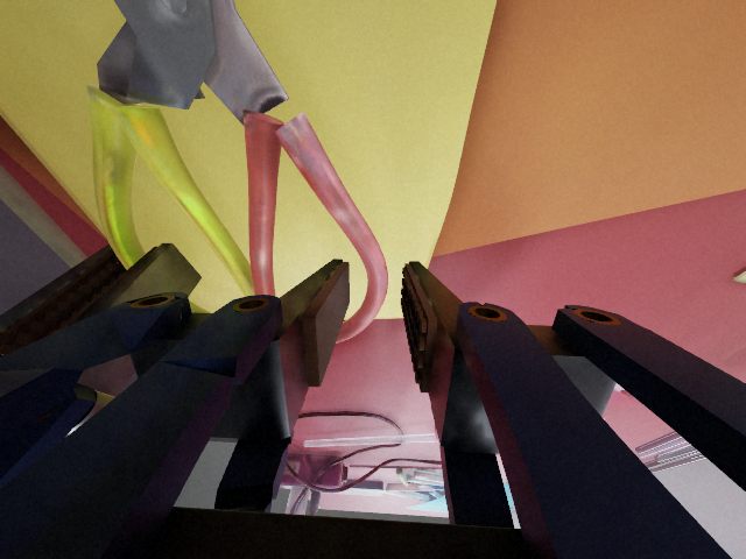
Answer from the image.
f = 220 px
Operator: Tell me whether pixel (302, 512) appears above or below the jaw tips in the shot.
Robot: below
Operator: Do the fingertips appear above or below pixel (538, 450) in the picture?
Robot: above
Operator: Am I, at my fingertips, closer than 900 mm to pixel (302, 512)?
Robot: yes
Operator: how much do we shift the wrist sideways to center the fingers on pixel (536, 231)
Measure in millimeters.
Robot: 72 right
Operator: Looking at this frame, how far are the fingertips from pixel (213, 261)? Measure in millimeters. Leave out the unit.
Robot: 80
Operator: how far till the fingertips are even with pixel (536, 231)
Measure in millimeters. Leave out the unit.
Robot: 9
